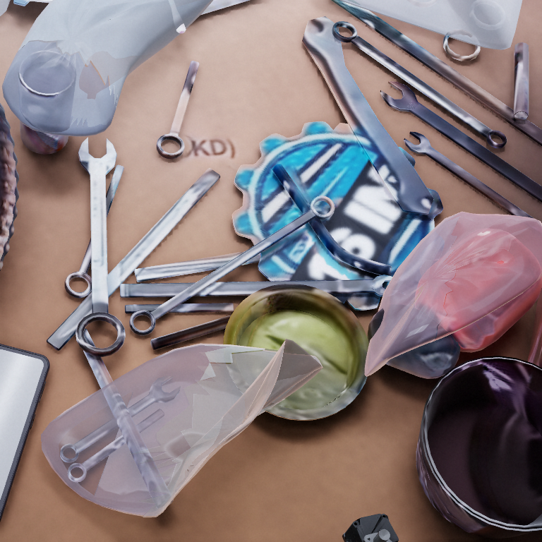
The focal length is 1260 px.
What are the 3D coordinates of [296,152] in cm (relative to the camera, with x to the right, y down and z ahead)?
(2.6, -11.9, 127.3)

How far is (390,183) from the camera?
126.7 cm

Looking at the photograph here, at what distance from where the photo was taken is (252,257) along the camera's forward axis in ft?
3.922

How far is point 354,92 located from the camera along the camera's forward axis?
4.348ft

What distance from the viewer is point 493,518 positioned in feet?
3.682

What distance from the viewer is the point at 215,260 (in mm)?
1201

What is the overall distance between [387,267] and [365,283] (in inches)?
1.12

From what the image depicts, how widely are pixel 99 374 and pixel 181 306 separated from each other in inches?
4.20

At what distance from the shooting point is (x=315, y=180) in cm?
126.1

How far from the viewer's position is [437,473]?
1068 mm

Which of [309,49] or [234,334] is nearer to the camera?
[234,334]

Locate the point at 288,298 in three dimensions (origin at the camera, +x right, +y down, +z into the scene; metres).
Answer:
(0.016, 0.025, 1.180)

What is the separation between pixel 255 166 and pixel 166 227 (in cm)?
11.4

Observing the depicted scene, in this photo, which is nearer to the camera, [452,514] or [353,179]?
[452,514]

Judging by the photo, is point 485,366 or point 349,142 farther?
point 349,142

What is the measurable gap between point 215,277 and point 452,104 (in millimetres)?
346

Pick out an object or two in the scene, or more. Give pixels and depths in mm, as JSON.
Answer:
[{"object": "long ring spanner", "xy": [265, 245], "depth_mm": 1200}, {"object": "metal tube", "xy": [520, 113], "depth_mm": 1342}, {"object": "dark tyre iron", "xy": [332, 243], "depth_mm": 1215}, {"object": "translucent plastic bag", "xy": [87, 31], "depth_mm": 1173}]

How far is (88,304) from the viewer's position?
1.154 m
